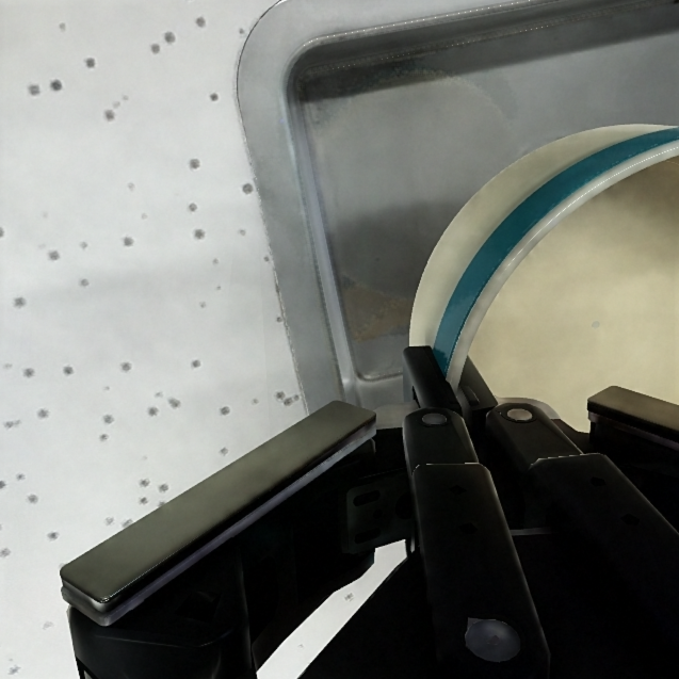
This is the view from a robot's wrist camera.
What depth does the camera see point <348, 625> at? Somewhere near 8.3 cm.
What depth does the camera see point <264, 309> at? Somewhere near 23.1 cm.
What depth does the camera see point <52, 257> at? Somewhere near 21.6 cm.
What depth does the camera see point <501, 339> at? Somewhere near 20.6 cm.
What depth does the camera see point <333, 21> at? Somewhere near 19.7 cm.
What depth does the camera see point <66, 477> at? Somewhere near 24.8 cm.
